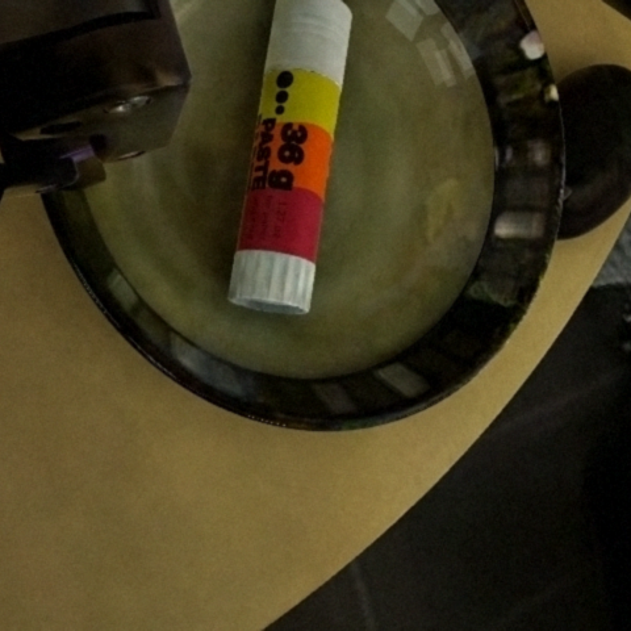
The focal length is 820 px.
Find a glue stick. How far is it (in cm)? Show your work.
Position in the image: (287, 103)
Opposite edges: (267, 311), (304, 69)
Size in pixels = √((304 - 267)² + (311 - 69)²) = 245 px
Physical size ≈ 8.7 cm
Distance from the camera = focal length × physical size / size in pixels = 820 × 8.7 / 245 = 29.1 cm
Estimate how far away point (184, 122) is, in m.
0.304
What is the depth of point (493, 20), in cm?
31.9
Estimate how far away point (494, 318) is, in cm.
31.3
